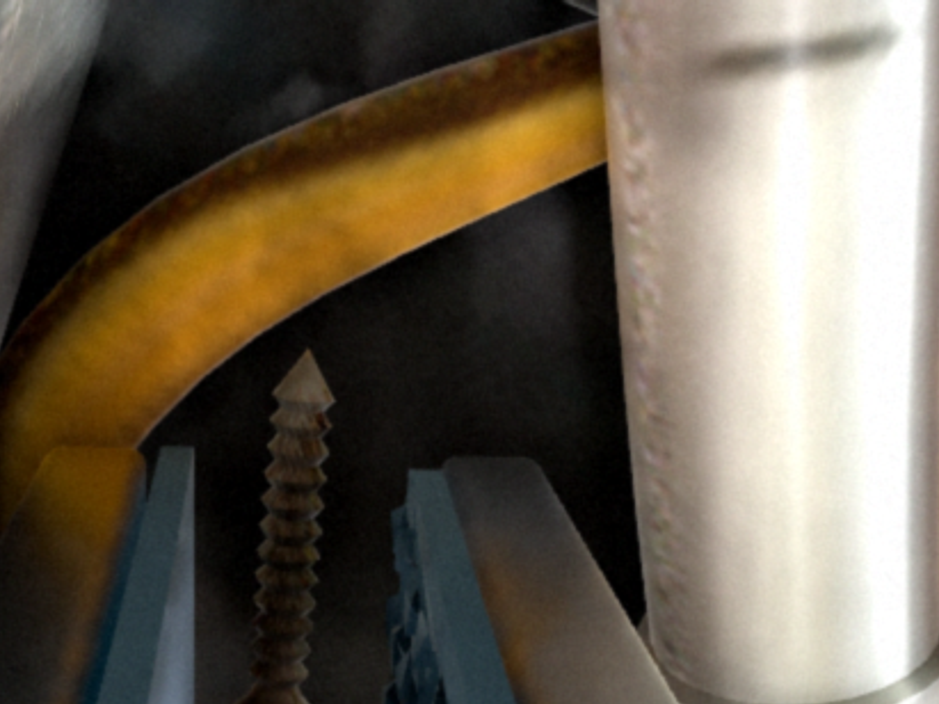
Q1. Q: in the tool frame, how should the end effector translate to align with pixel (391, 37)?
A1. Approximately 0.7 cm to the right and 3.3 cm up.

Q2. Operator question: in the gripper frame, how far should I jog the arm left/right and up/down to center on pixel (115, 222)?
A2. In the gripper's frame, pointing the fingers straight at pixel (115, 222) calls for a shift of 1.2 cm to the left and 2.1 cm up.

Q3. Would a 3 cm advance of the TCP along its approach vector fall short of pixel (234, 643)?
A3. no

